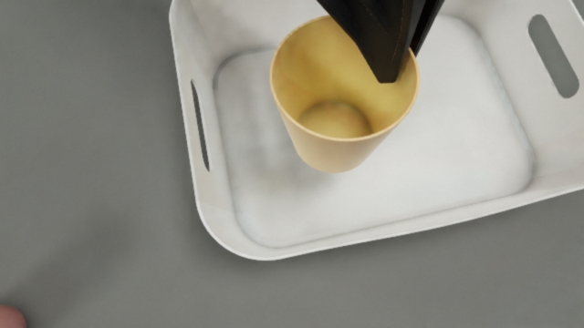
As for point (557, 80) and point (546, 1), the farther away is point (557, 80).
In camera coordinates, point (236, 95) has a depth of 13 inches.
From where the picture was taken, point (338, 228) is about 11 inches away.
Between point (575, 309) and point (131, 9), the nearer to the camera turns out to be point (575, 309).
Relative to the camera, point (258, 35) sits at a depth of 13 inches.
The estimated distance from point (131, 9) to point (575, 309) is 18 inches.
